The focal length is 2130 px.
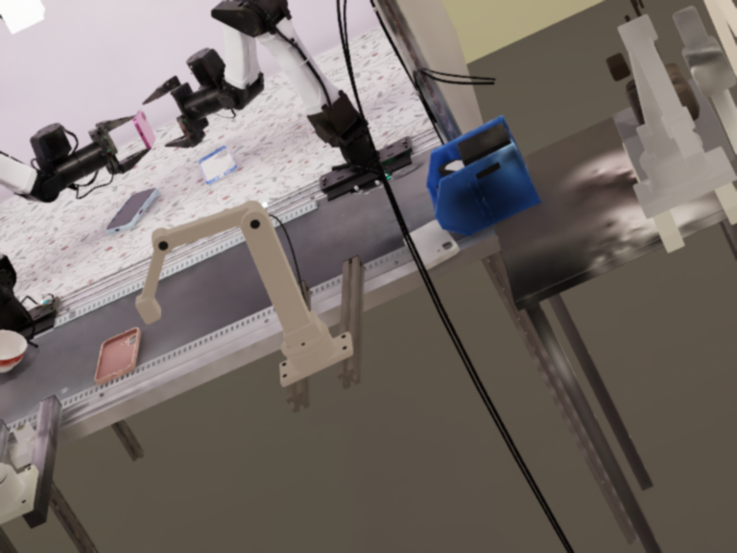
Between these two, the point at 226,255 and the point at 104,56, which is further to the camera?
the point at 104,56

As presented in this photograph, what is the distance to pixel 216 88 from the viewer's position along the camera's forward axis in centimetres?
439.8

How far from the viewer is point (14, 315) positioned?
4354mm

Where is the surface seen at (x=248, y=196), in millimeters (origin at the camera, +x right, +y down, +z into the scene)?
(-250, -166, 4434)

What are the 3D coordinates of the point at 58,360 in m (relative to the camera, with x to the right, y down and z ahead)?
(-0.606, 0.164, 4.167)

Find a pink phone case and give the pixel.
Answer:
[111,350]

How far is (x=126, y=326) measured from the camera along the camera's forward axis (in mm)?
4156

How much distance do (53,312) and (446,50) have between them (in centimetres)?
97.0

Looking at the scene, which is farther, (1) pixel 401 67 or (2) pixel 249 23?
(1) pixel 401 67

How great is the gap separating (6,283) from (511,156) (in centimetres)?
116.3

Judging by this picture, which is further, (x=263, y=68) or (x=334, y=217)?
(x=263, y=68)

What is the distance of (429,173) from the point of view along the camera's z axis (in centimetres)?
389.0

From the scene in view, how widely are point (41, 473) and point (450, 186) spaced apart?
87.2 centimetres

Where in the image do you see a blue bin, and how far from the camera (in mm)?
(466, 196), 3774 mm

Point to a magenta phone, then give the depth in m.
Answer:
(140, 121), 4.475 m

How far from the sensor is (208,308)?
13.301 feet

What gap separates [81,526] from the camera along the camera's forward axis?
4.716 m

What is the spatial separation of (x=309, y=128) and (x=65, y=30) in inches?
28.34

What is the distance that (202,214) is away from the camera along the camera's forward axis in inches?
175.64

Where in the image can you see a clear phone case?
(209,170)

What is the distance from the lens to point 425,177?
4.116 m
